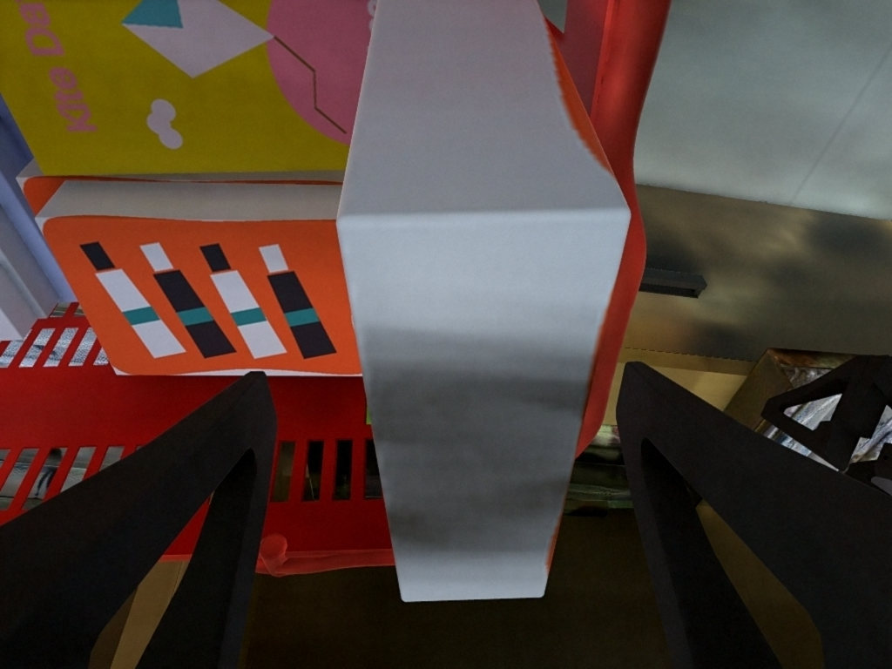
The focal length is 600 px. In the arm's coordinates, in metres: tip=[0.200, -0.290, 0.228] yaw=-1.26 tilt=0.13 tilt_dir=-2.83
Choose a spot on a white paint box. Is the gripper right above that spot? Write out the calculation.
White paint box: pixel (45, 294)
Spot straight below the gripper: (434, 41)
Gap right in the picture ≈ -0.253 m
Gap up in the picture ≈ -0.157 m
Picture right, in the arm's axes = (cos(yaw), sin(yaw)) = (cos(-1.26), sin(-1.26)) = (0.306, -0.952)
Picture up, in the arm's axes = (-sin(yaw), cos(yaw)) = (0.952, 0.306)
Move = gap right * picture right + gap up * picture up = -0.253 * (0.306, -0.952) + (-0.157) * (0.952, 0.306) = (-0.227, 0.193) m
Target = tip + move = (0.200, -0.290) + (-0.227, 0.193) = (-0.027, -0.097) m
Distance to move = sqrt((-0.227)^2 + 0.193^2) = 0.298 m
Lined up (within 0.02 m)? 0.298 >= 0.02, so no
